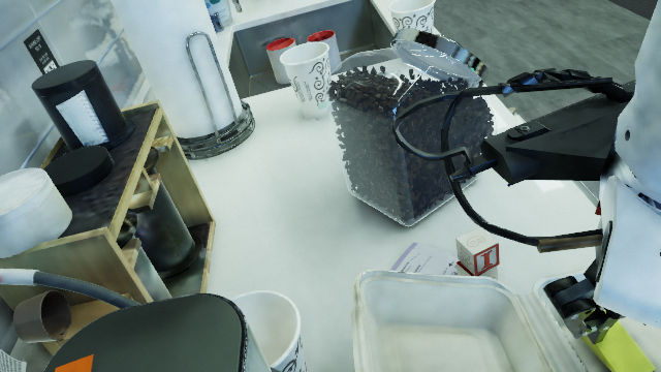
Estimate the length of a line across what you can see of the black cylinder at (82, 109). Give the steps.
Actual size: about 6.6 cm
Edges: (53, 123), (112, 95)
Apparent size = sqrt((112 - 53)^2 + (123 - 95)^2) = 65 px
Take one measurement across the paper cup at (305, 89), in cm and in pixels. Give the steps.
Actual size: about 13.3 cm
Edges: (304, 43), (307, 117)
Apparent size = sqrt((307 - 304)^2 + (117 - 43)^2) = 74 px
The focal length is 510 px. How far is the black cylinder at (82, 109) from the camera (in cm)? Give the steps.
Distance from the camera = focal length * actual size / apparent size = 510 * 6.6 / 65 = 51.8 cm
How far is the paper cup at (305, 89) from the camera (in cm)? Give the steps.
Distance from the camera = focal length * actual size / apparent size = 510 * 13.3 / 74 = 91.7 cm
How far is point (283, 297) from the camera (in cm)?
43.6
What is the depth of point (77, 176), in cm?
49.3
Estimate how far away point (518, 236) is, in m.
0.314
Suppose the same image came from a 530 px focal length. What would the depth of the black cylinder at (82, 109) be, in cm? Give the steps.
Distance from the camera = focal length * actual size / apparent size = 530 * 6.6 / 65 = 53.8 cm
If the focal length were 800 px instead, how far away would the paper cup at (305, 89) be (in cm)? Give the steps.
Distance from the camera = focal length * actual size / apparent size = 800 * 13.3 / 74 = 143.8 cm
